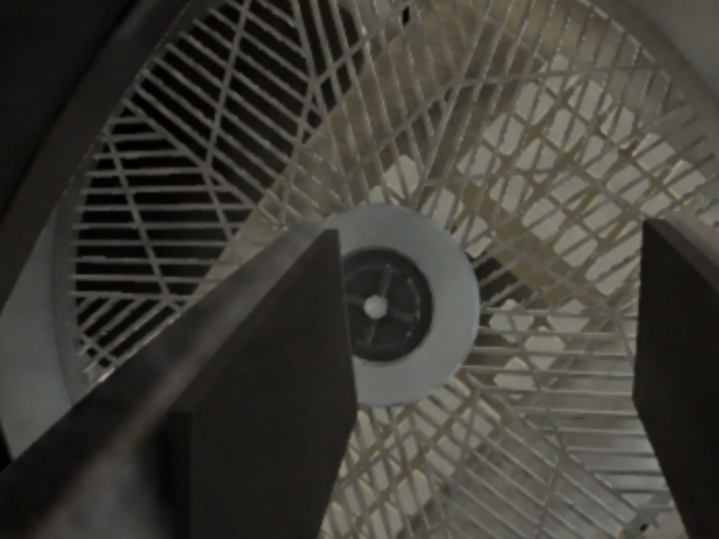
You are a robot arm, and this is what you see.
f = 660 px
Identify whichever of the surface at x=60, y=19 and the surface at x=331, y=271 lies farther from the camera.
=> surface at x=60, y=19
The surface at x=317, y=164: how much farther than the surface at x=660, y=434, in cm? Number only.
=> 23.5
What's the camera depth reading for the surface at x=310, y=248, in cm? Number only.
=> 8.0
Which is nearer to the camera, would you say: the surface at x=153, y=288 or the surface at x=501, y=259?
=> surface at x=501, y=259
